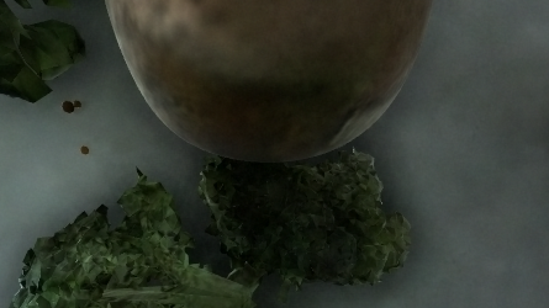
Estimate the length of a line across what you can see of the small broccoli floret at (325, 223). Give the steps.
Real size ≈ 4.6 cm
Endpoints: (204, 231), (406, 219)
Size in the image = √((406 − 204)² + (231 − 219)²) = 202 px
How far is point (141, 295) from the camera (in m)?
0.07
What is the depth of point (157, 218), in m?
0.08
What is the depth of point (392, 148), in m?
0.09
